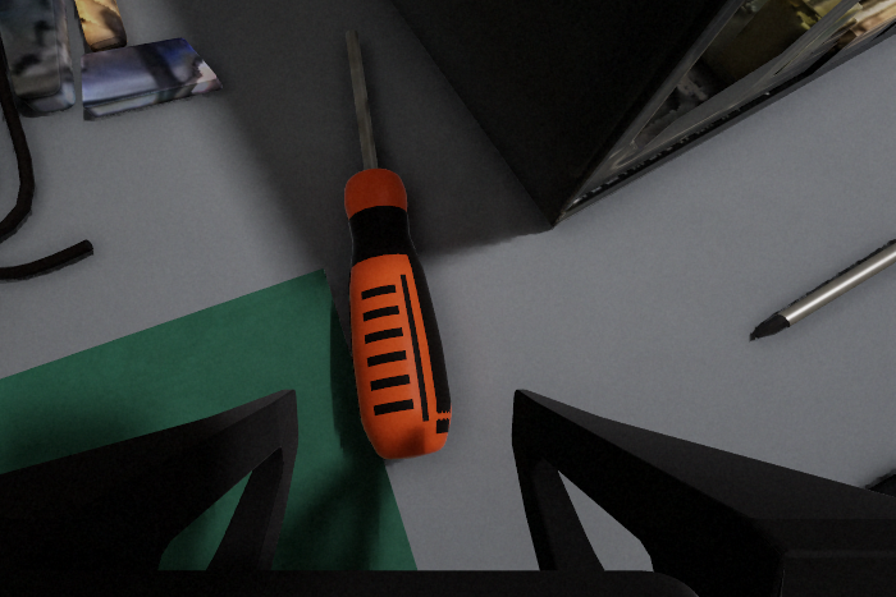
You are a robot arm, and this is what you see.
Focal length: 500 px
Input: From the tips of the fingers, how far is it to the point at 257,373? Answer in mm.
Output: 86
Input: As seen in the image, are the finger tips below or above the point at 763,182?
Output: below
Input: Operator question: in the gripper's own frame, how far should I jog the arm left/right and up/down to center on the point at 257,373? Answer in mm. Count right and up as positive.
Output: -54, -23
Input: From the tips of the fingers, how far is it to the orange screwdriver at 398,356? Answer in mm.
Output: 39
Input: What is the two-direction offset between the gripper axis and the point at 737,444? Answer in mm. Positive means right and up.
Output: 120, -45
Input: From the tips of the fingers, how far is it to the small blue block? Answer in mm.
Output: 190
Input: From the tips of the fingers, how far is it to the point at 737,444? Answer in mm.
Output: 138
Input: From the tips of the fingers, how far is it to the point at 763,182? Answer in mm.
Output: 191
